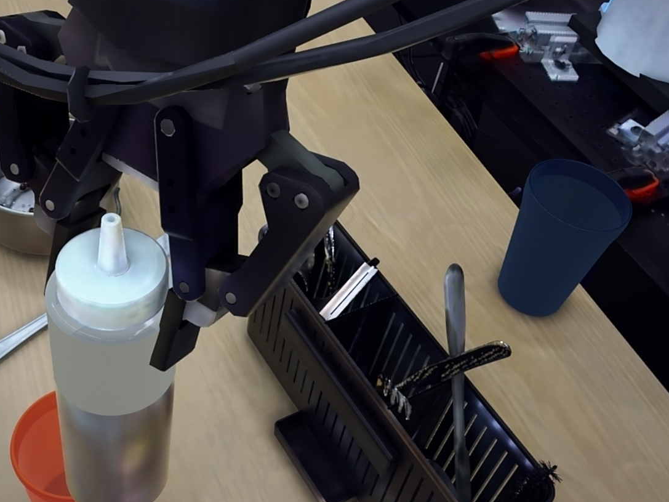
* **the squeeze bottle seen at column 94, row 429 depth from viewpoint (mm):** 332
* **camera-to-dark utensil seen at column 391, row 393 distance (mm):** 447
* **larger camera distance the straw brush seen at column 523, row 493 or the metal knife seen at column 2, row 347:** metal knife
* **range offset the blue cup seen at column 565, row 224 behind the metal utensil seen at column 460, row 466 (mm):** 105
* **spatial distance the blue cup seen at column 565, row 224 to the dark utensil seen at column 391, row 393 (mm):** 248
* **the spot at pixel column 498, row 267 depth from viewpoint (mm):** 754
